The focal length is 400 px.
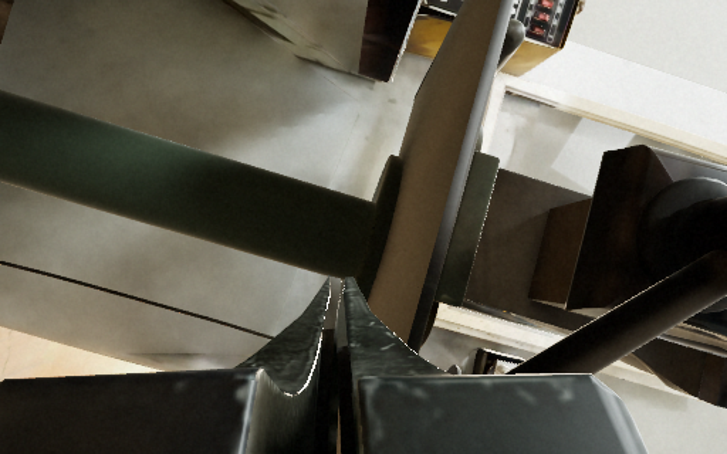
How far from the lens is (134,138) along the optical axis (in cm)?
51.7

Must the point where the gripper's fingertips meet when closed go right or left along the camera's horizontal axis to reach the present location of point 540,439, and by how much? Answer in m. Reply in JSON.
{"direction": "right", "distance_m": 0.021}

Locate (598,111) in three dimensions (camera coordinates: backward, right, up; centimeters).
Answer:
(-88.8, 52.1, 25.6)

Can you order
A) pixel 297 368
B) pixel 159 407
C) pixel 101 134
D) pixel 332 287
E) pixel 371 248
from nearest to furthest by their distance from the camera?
pixel 159 407, pixel 297 368, pixel 332 287, pixel 371 248, pixel 101 134

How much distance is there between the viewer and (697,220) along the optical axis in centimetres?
13.9

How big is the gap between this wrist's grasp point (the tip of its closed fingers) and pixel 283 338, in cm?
5.2

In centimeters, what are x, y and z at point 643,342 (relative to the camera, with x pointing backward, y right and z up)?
(-12.2, 8.6, -3.5)

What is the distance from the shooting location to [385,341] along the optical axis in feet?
0.28

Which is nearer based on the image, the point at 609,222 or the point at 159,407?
the point at 159,407

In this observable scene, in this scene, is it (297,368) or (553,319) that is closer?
(297,368)

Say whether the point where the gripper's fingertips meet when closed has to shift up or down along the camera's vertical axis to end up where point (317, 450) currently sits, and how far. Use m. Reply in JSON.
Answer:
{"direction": "down", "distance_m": 0.025}

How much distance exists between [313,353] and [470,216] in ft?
0.62

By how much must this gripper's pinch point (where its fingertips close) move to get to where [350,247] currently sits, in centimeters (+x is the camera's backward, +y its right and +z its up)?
(-37.3, -0.9, -1.0)

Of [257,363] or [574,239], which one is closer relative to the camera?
[257,363]

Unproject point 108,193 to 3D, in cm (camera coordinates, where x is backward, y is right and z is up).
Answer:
(-50.2, -31.9, 4.2)

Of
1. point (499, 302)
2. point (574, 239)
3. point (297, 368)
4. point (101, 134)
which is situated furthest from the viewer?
point (101, 134)

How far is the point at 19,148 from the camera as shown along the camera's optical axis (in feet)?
1.60

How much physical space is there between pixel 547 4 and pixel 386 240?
1.825 ft

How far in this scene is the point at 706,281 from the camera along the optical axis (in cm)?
12.3

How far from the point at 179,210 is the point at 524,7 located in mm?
665

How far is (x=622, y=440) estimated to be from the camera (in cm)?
2.8

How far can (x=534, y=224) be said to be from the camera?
25.7 centimetres

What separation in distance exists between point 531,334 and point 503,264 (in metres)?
0.67

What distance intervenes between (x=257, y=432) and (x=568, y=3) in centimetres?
87.5

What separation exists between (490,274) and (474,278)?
1.0 centimetres

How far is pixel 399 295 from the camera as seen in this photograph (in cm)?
28.9

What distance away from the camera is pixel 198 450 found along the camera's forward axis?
0.03 m
